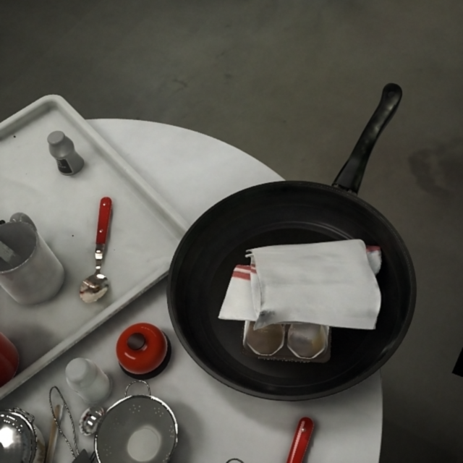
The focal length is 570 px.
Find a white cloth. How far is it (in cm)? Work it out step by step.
Location: (275, 274)
Endpoints: (228, 285), (378, 284)
Apparent span = √((378 - 228)² + (285 - 284)²) = 150 px
Actual span ≈ 17.7 cm
Distance = focal length · actual span / apparent span = 570 · 17.7 / 150 = 67.3 cm
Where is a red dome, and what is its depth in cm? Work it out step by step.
Location: (142, 347)
Endpoints: (123, 371), (163, 331)
Apparent span = √((163 - 123)² + (371 - 331)²) = 57 px
Actual span ≈ 7.2 cm
Distance = focal length · actual span / apparent span = 570 · 7.2 / 57 = 72.0 cm
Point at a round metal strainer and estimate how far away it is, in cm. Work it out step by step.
Location: (129, 423)
Endpoints: (100, 421), (176, 421)
Apparent span = 176 - 100 = 76 px
Actual span ≈ 9.0 cm
Distance = focal length · actual span / apparent span = 570 · 9.0 / 76 = 67.5 cm
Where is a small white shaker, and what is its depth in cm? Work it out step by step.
Location: (92, 387)
Endpoints: (76, 392), (99, 368)
Apparent span = √((99 - 76)² + (392 - 368)²) = 33 px
Actual span ≈ 3.8 cm
Distance = focal length · actual span / apparent span = 570 · 3.8 / 33 = 65.6 cm
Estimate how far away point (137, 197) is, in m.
0.882
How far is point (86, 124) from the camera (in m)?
0.954
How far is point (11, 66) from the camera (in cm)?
228.1
